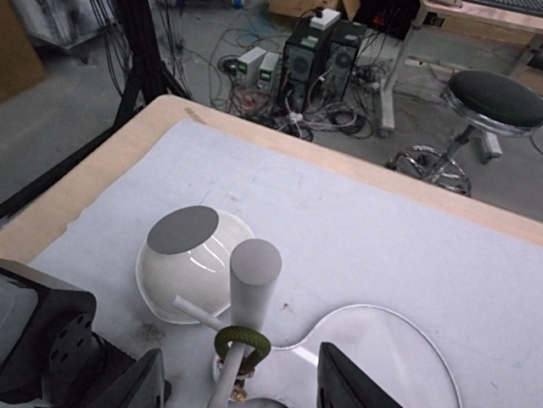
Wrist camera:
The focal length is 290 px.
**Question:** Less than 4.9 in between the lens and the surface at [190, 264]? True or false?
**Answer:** false

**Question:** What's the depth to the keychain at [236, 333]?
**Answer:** about 5.5 in

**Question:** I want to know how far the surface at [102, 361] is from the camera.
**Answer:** about 10.9 in

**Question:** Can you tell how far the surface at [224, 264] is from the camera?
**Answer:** about 11.2 in

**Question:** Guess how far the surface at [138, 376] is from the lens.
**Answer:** about 2.8 in

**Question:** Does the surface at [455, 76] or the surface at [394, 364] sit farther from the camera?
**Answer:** the surface at [455, 76]

